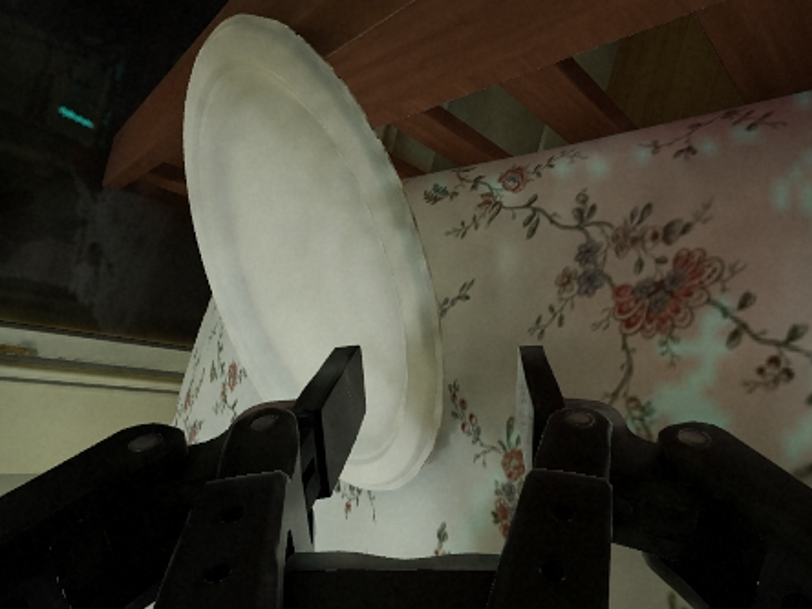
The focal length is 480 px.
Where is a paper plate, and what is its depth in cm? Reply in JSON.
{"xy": [341, 238], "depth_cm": 22.8}
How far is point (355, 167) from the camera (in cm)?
17.6
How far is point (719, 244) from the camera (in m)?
0.181
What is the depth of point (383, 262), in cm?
21.0
